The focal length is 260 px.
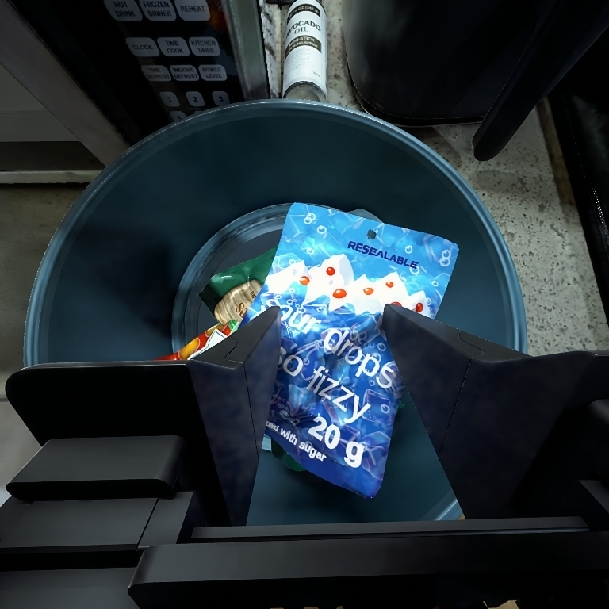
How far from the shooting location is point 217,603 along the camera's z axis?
0.029m

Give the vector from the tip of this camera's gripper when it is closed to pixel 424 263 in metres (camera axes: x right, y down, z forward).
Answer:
(0.048, -0.025, 0.010)

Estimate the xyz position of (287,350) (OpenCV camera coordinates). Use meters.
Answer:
(-0.007, 0.019, 0.106)

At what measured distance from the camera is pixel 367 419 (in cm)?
10.6

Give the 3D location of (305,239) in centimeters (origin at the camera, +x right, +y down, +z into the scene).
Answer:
(0.1, -3.3, 13.0)

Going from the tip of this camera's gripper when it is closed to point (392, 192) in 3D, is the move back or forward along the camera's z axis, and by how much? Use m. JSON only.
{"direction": "forward", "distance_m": 0.099}

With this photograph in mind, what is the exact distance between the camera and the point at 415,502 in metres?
0.149

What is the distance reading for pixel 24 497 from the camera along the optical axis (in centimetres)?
3.9

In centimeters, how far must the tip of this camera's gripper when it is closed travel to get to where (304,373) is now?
2.7

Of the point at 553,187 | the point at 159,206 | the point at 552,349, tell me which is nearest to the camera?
the point at 159,206

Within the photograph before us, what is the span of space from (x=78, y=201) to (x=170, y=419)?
196 millimetres

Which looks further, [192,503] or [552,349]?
[552,349]

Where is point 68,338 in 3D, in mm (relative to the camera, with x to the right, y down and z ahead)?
(-155, 22, 168)

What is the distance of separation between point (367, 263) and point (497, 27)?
0.943 feet

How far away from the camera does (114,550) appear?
3.4 centimetres

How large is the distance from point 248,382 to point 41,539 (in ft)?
0.128

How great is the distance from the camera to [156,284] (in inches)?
9.04

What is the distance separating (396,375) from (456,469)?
0.042 metres

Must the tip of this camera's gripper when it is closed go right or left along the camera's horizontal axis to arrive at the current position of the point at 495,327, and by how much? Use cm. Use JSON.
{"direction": "right", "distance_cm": 11.4}

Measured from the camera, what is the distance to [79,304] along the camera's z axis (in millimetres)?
177

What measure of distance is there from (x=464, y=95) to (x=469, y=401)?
1.214 ft

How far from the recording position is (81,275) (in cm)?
17.7

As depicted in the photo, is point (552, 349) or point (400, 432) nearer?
point (400, 432)

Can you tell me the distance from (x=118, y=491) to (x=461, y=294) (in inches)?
8.53

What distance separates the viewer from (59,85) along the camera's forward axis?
14.2 cm

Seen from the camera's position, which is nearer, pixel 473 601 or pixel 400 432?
pixel 473 601

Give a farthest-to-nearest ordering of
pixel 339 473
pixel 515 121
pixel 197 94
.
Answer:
pixel 515 121 → pixel 197 94 → pixel 339 473
